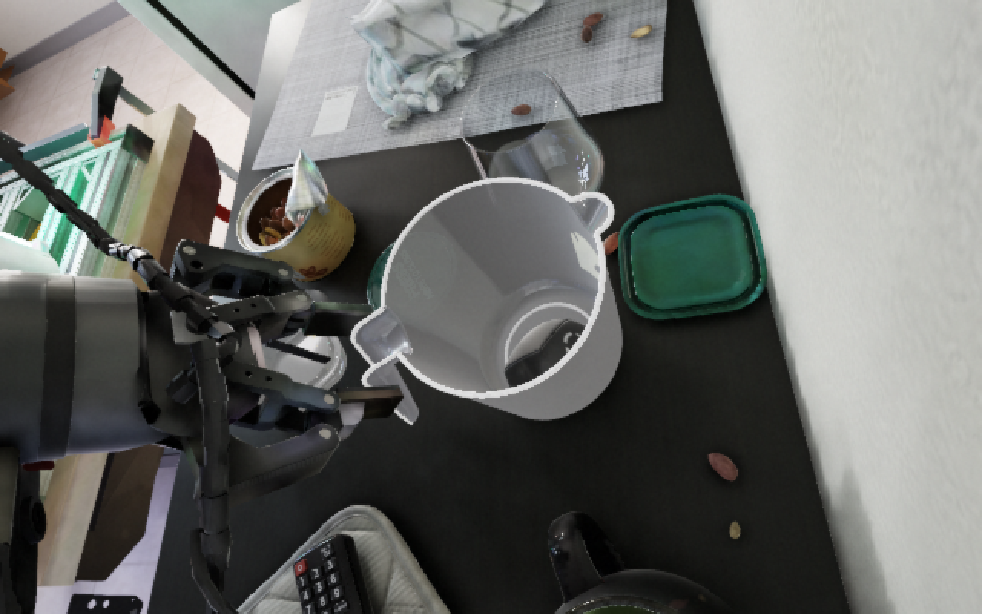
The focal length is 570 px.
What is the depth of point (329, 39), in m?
0.681
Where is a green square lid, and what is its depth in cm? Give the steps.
Position in the image: (672, 272)
Edge pixels: (620, 269), (762, 246)
Size in pixels = sqrt((762 - 620)**2 + (269 - 246)**2) = 144 px
Actual size ~ 9.2 cm
Depth = focal length * actual size / size in pixels = 570 * 9.2 / 144 = 36.4 cm
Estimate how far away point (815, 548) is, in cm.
30.1
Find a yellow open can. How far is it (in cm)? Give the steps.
Position in the image: (335, 238)
Edge pixels: (260, 182), (334, 271)
Size in pixels = sqrt((334 - 260)**2 + (271 - 182)**2) = 116 px
Actual size ~ 10.6 cm
Depth = focal length * actual size / size in pixels = 570 * 10.6 / 116 = 52.1 cm
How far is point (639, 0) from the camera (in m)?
0.502
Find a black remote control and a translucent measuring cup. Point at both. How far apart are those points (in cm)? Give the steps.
Black remote control: pixel (327, 593), depth ~ 36.2 cm
Translucent measuring cup: pixel (500, 238), depth ~ 37.7 cm
Gap across the image ~ 25.2 cm
Depth gap = 37.7 - 36.2 = 1.5 cm
Total distance = sqrt(gap across the image**2 + depth gap**2) = sqrt(25.2**2 + 1.5**2) = 25.2 cm
